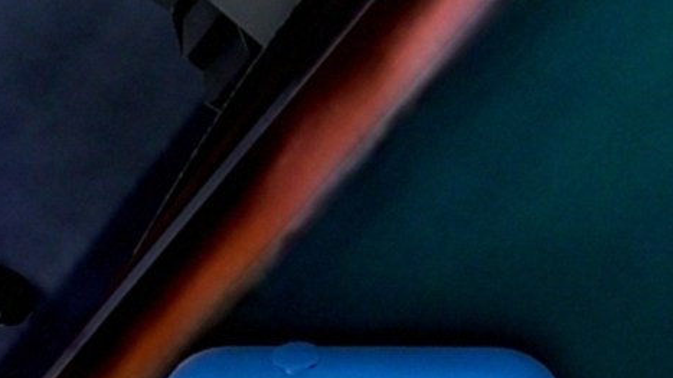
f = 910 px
From where this photo was taken, how far away is the blue watch case at column 368, row 372? (in inches) Answer in a sentence.
Judging by eye, the blue watch case at column 368, row 372 is 3.8 in from the camera.
From where this photo was taken, how far away is the surface at column 216, row 344? (in inches) Answer in a sentence.
Judging by eye, the surface at column 216, row 344 is 4.2 in from the camera.
From where this photo was taken, how far away is the surface at column 336, row 94? (in inches) Answer in a sentence.
Judging by eye, the surface at column 336, row 94 is 3.9 in from the camera.
From where this photo was taken, how far away is the surface at column 49, row 35? (in inches) Answer in a sentence.
Judging by eye, the surface at column 49, row 35 is 34.3 in from the camera.
From where this photo was taken, how far away is the surface at column 152, row 159? (in inches) Answer in a sentence.
Judging by eye, the surface at column 152, row 159 is 35.7 in from the camera.
From where this photo was taken, how far away is the surface at column 152, row 39? (in inches) Answer in a sentence.
Judging by eye, the surface at column 152, row 39 is 33.9 in from the camera.
camera to the surface at column 480, row 3 distance pls
(in inches) Answer in a sentence.
The estimated depth of the surface at column 480, row 3 from the camera is 3.6 in.
